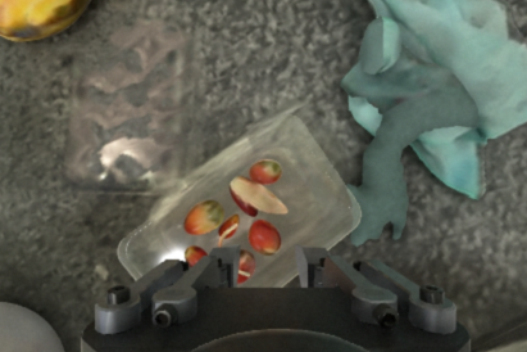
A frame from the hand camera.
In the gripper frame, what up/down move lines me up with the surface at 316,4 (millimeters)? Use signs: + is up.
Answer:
+185
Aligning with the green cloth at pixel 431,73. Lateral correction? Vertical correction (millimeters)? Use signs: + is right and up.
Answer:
[+114, +118]
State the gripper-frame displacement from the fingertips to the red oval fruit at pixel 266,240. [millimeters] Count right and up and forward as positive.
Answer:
[-1, +3, +18]
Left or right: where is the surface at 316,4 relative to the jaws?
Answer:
right
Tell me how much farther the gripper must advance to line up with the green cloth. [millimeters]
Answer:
20
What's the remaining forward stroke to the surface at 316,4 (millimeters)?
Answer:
53
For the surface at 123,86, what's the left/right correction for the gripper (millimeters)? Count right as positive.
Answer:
-114
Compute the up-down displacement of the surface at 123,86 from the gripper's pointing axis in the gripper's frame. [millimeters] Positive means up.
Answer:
+118
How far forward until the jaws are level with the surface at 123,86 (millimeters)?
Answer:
49
